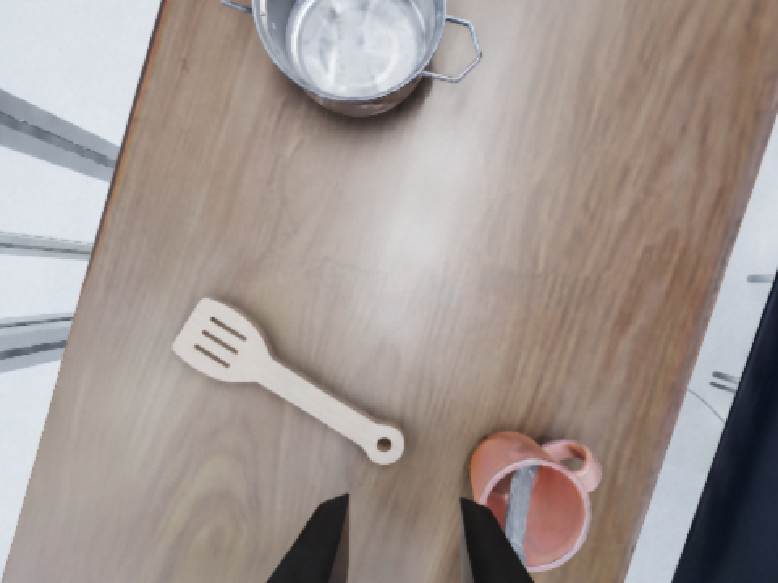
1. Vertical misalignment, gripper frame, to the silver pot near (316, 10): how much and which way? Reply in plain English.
Move 24.0 cm up.
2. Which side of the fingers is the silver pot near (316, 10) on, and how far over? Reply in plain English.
About 5.5 cm to the left, I think.
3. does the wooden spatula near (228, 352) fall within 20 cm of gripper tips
yep
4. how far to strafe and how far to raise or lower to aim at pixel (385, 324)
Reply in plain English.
Go 1.3 cm to the left and 4.8 cm up.
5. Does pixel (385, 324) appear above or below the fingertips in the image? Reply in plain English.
In the image, pixel (385, 324) is above the fingertips.
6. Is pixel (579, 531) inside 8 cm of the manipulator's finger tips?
nope
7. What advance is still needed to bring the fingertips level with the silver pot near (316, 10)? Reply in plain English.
Roughly 10.0 cm ahead of the tips.
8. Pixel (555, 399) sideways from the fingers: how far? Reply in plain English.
For pixel (555, 399): 9.9 cm to the right.
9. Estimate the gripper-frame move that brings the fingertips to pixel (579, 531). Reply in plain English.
Using the gripper's own axes, the move from the fingertips to pixel (579, 531) is 9.1 cm to the right, 5.4 cm down and 5.8 cm forward.
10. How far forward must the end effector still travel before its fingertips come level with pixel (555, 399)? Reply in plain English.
10.1 cm.
